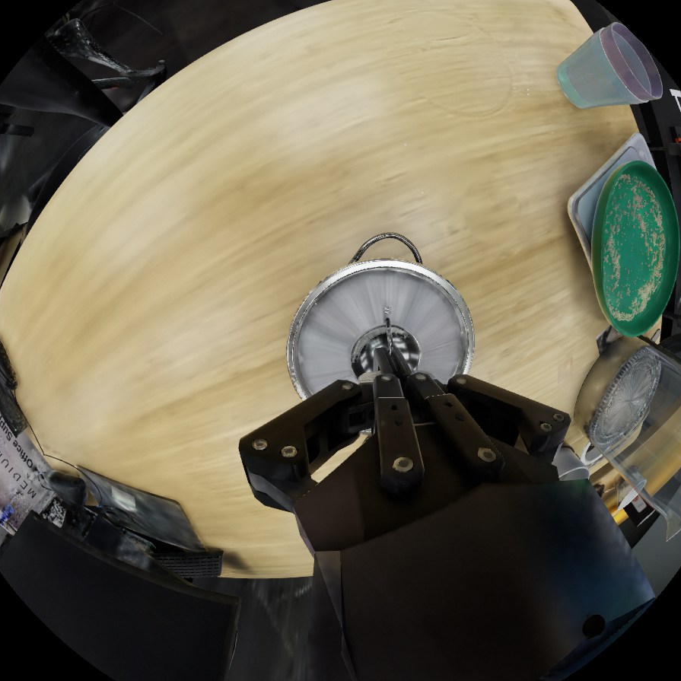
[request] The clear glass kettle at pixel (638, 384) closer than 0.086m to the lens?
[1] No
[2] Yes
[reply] 1
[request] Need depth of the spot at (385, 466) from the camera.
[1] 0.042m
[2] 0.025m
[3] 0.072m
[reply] 3
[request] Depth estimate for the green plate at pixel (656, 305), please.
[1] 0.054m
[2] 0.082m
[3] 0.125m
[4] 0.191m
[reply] 4
